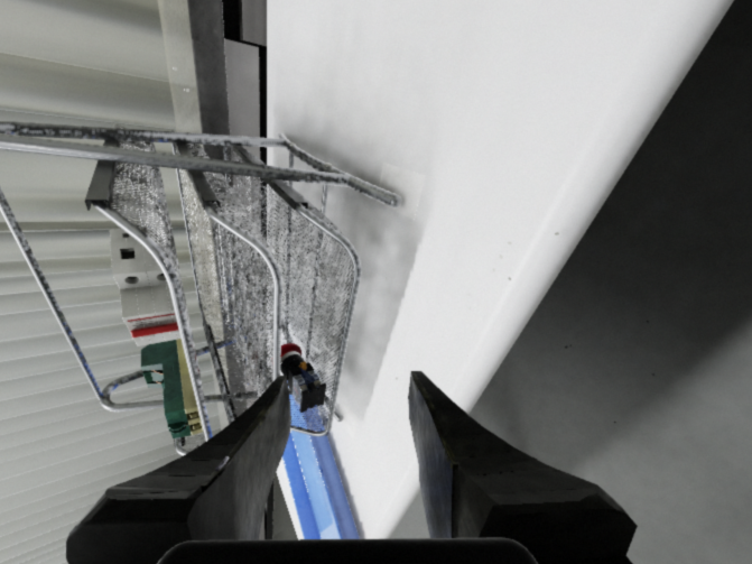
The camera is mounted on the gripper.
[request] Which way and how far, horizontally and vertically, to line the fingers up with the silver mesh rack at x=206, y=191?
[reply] left 3.8 inches, up 3.0 inches
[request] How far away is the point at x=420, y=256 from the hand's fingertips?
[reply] 5.3 inches
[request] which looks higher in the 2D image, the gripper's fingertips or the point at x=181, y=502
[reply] the gripper's fingertips
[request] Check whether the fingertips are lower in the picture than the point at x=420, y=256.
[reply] yes
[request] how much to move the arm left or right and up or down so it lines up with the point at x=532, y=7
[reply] right 3.3 inches, up 5.9 inches
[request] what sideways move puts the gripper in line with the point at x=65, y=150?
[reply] left 7.4 inches
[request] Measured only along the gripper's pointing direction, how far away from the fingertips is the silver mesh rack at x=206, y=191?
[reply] 4.6 inches
